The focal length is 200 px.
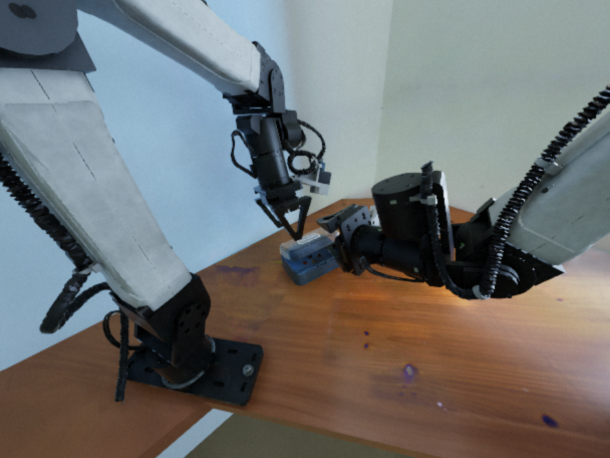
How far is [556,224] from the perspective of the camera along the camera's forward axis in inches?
6.22

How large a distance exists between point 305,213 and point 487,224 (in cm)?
23.3

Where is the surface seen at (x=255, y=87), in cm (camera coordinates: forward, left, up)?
(26.6, 6.6, 18.8)

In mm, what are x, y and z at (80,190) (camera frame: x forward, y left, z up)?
(144, 162, 28)

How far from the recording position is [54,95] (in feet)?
0.393

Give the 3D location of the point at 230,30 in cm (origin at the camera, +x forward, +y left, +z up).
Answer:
(22.2, 8.4, 22.3)

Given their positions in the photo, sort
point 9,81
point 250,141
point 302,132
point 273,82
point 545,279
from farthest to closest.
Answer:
point 302,132 → point 250,141 → point 273,82 → point 545,279 → point 9,81

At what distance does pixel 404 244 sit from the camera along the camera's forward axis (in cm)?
24.8

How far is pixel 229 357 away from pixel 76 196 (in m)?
0.262

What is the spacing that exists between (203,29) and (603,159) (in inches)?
13.30

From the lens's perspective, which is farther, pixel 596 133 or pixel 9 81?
pixel 596 133

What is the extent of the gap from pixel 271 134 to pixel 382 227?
22.4 cm

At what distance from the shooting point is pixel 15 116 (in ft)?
0.364

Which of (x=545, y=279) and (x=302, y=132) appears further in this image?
(x=302, y=132)

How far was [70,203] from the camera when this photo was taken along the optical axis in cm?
14.1

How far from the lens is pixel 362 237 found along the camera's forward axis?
298mm

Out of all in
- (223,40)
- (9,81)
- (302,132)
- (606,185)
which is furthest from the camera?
(302,132)

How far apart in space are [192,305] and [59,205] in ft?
0.467

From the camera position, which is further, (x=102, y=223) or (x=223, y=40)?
(x=223, y=40)

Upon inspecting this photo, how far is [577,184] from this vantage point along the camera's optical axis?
14.4 centimetres

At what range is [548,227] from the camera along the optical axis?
161 mm

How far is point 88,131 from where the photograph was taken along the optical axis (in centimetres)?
13.9

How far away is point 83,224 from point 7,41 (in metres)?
0.105
